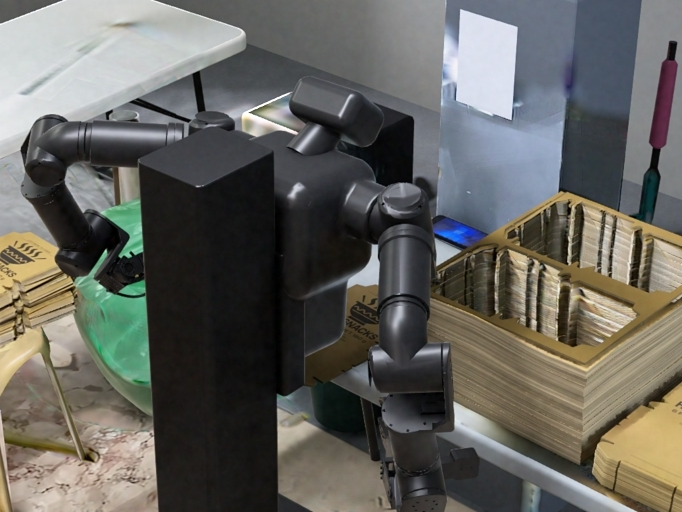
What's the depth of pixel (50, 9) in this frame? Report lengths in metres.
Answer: about 4.90 metres
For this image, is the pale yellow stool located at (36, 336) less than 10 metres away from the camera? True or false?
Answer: true
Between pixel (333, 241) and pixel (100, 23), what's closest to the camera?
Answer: pixel (333, 241)
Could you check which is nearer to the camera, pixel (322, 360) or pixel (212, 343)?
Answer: pixel (212, 343)
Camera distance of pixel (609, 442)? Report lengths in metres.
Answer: about 2.94 metres
